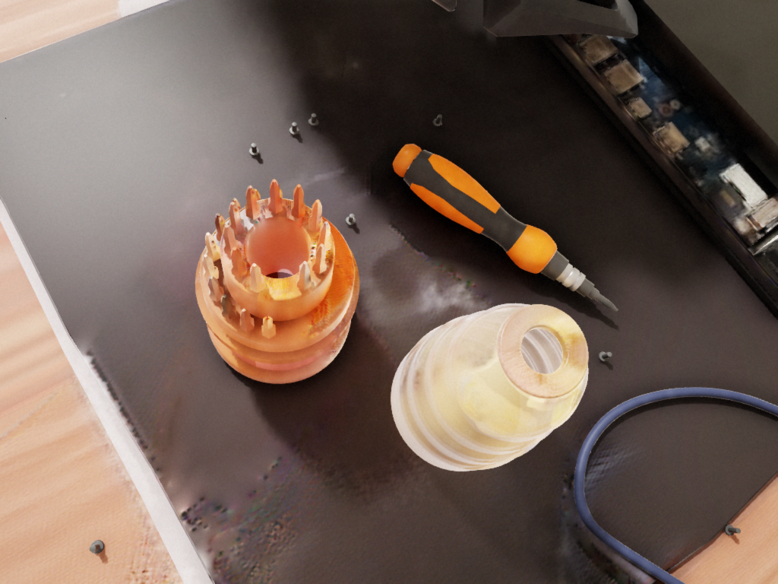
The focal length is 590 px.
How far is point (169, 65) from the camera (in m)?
0.25
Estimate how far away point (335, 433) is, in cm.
21.6
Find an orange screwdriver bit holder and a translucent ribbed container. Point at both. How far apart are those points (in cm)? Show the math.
Orange screwdriver bit holder: pixel (265, 319), depth ≈ 16.1 cm
Translucent ribbed container: pixel (517, 363), depth ≈ 14.8 cm
Gap in the image plane ≈ 6.7 cm
Depth gap = 16.1 - 14.8 = 1.3 cm
Distance = √(gap in the image plane² + depth gap²) = √(6.7² + 1.3²) = 6.8 cm
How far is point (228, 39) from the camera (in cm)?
26.2
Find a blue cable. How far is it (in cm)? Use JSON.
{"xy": [662, 572], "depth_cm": 21.5}
